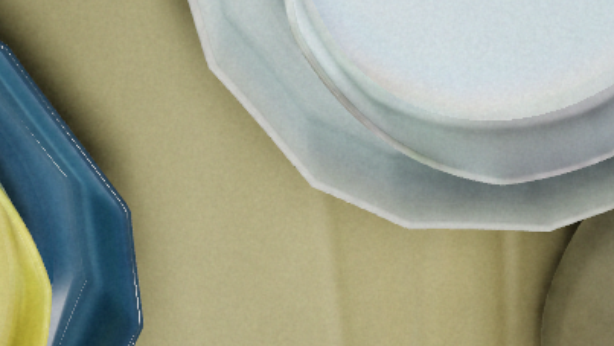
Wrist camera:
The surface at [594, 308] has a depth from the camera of 0.210 metres.
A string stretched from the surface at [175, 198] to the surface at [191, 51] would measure 0.032 metres.
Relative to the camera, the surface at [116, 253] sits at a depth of 0.177 metres.
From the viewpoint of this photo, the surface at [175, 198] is 0.193 metres away.
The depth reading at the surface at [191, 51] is 0.179 metres.
